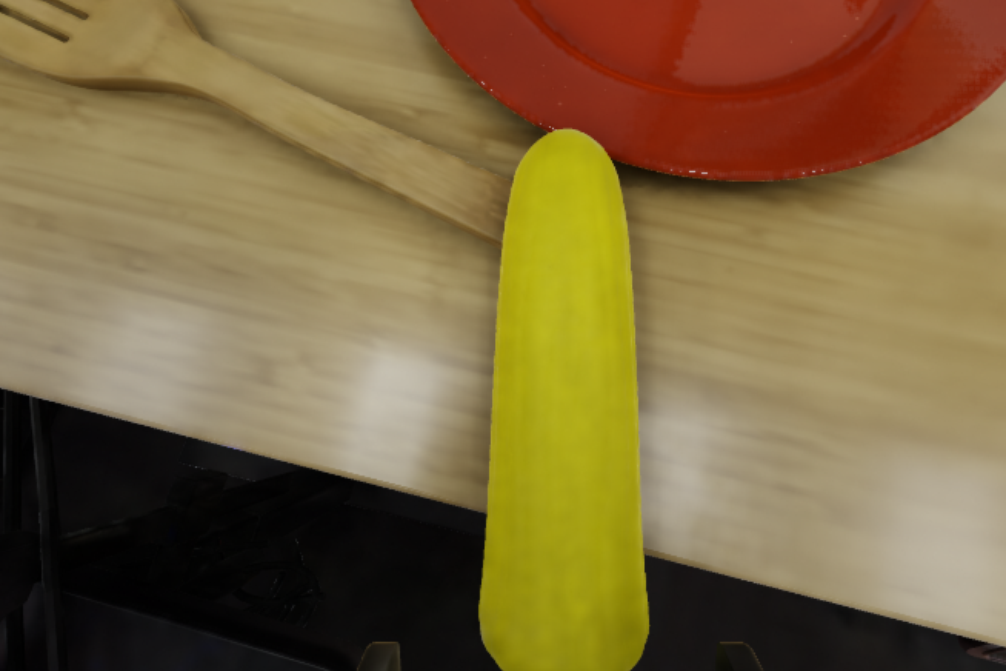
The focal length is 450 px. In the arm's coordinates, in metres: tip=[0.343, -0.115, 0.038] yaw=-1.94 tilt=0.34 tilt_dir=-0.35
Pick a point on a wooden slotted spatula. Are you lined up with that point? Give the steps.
Wooden slotted spatula: pixel (113, 34)
Spot straight below the gripper: (554, 592)
Gap right in the picture ~ -0.174 m
Gap up in the picture ~ 0.198 m
Picture right, in the arm's axes = (cos(yaw), sin(yaw)) = (cos(-1.94), sin(-1.94)) = (-0.361, -0.933)
Picture up, in the arm's axes = (-sin(yaw), cos(yaw)) = (0.933, -0.361)
Move = gap right * picture right + gap up * picture up = -0.174 * (-0.361, -0.933) + 0.198 * (0.933, -0.361) = (0.248, 0.091) m
Goal = tip + move = (0.343, -0.115) + (0.248, 0.091) = (0.591, -0.024) m
Distance to move = sqrt(0.248**2 + 0.091**2) = 0.264 m
Lined up (within 0.02 m)? 0.264 >= 0.02, so no
